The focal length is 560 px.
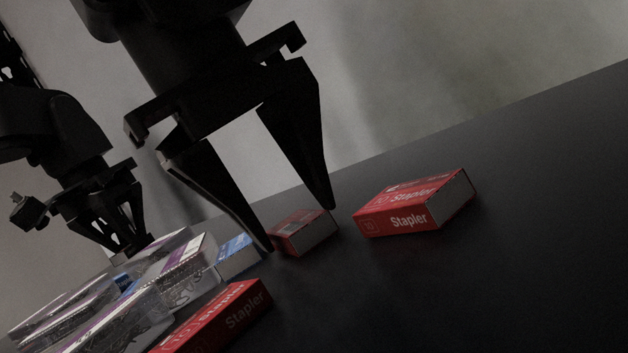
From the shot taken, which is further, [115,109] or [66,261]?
[66,261]

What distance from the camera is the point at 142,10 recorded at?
0.276 metres

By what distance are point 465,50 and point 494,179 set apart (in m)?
0.160

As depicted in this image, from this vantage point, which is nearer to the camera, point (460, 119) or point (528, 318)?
point (528, 318)

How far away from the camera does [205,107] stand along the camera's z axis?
27.6 centimetres

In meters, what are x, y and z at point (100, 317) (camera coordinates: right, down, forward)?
(-0.119, 0.079, 0.313)

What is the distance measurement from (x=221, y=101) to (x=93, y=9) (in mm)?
73

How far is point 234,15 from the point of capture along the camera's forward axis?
12.01 inches

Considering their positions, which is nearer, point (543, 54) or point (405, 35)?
point (543, 54)

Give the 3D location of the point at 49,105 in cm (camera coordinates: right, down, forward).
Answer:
(-29.4, -7.9, 62.1)

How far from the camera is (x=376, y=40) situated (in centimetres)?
41.5

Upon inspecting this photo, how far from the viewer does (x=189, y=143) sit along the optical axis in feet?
0.961

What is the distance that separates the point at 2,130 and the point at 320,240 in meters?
0.431

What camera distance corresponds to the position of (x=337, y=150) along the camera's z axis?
0.501m

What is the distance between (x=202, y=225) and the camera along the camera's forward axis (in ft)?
2.241

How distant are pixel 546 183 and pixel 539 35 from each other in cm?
16.6

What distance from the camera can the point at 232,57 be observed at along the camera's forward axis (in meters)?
0.282
